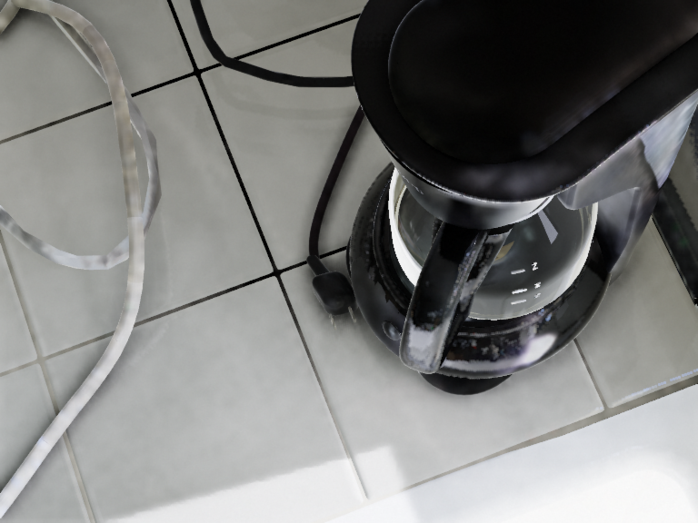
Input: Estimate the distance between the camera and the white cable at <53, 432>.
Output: approx. 1.053 m
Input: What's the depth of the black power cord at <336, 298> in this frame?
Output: approx. 1.069 m
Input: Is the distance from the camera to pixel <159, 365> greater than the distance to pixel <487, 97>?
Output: yes
